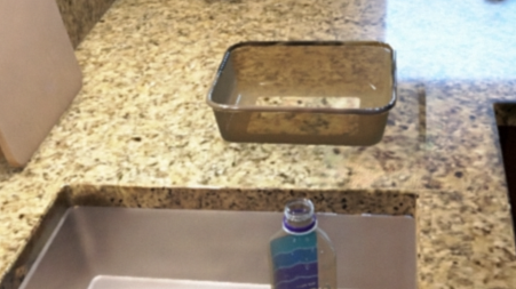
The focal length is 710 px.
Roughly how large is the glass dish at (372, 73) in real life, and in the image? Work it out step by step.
Physical size ≈ 21.2 cm
Opposite edges: (207, 93), (396, 93)
Apparent size = 396 - 207 = 189 px
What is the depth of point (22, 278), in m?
0.722
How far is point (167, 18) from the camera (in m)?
1.165
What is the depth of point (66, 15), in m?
1.071
